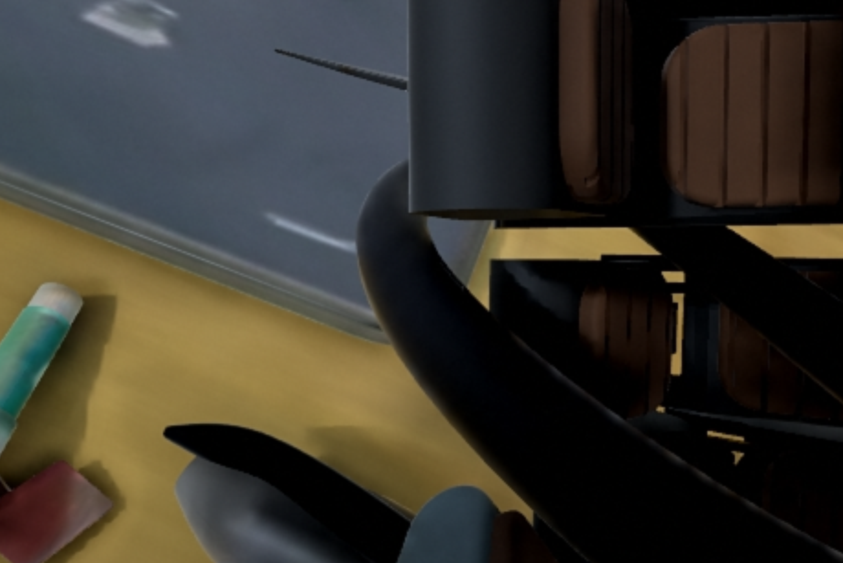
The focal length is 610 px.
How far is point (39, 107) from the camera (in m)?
0.33
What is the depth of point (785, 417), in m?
0.08
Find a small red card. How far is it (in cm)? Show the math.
Location: (22, 521)
Edge pixels: (17, 486), (63, 546)
Size in the image = √((63 - 17)² + (546 - 486)²) = 76 px
Actual size ≈ 2.9 cm
Depth = focal length · actual size / size in the image = 610 · 2.9 / 76 = 23.3 cm
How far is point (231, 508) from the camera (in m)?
0.18
